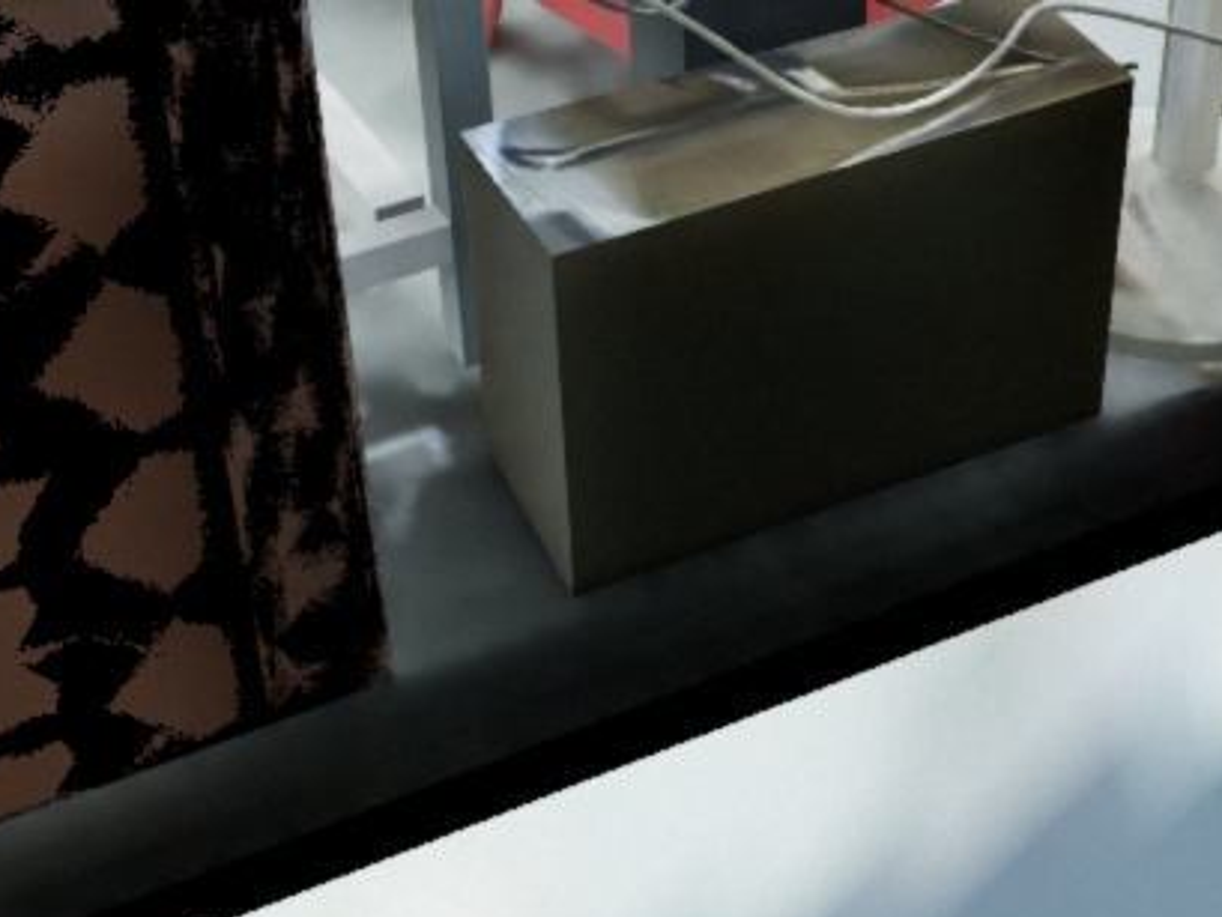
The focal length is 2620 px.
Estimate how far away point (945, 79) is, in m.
1.750
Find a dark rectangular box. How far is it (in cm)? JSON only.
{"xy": [712, 389], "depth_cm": 172.5}
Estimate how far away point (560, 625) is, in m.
1.759
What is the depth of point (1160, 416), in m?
1.911
